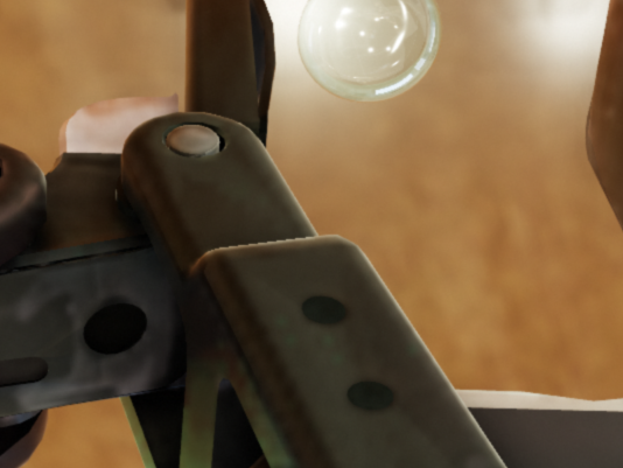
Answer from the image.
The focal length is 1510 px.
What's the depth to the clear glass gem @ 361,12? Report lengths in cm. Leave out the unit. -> 18.1
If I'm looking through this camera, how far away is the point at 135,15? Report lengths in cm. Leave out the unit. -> 18.7
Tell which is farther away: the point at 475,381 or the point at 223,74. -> point at 475,381
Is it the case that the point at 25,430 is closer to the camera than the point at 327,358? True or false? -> false
